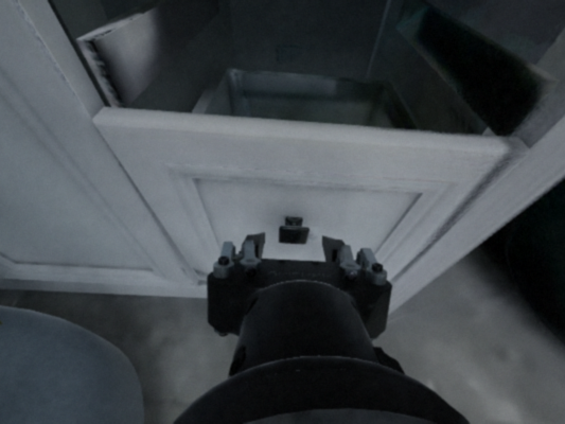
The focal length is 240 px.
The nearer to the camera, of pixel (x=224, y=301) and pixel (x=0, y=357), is pixel (x=224, y=301).
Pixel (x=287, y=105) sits 39.9 centimeters from the camera.
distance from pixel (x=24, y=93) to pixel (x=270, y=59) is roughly 49.8 centimeters
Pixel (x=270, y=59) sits 54.4 centimeters from the camera.
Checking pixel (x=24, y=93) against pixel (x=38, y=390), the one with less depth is pixel (x=24, y=93).
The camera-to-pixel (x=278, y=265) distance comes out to 13.4 centimeters.
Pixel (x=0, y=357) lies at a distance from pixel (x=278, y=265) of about 38.0 centimeters.
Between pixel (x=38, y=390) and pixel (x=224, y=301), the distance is 33.2 centimeters.
